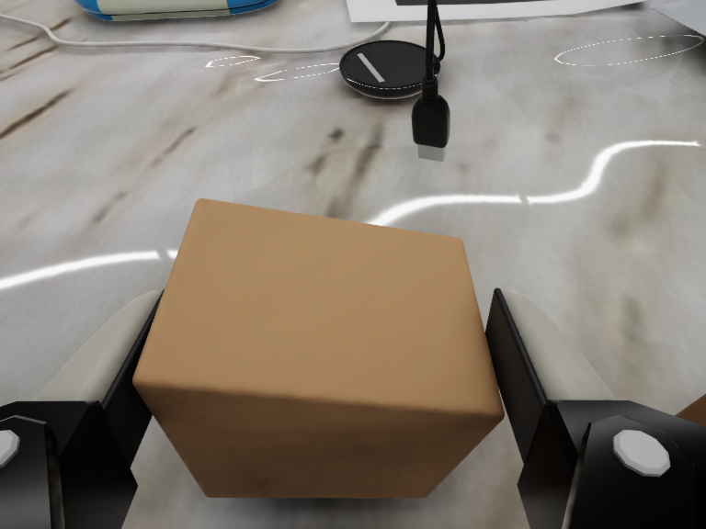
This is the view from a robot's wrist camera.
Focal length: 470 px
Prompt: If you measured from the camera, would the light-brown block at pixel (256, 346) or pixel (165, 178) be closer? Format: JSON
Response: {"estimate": "light-brown block at pixel (256, 346)"}

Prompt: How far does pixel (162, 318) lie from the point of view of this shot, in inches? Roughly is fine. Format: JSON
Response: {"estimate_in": 4}

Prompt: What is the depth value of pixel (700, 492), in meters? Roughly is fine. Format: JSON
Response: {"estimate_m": 0.06}

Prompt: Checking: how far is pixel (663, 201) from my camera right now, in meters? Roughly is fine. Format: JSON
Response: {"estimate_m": 0.22}

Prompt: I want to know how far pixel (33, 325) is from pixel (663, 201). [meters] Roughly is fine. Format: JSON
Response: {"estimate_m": 0.28}

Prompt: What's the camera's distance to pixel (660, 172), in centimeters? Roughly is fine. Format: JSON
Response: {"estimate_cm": 23}

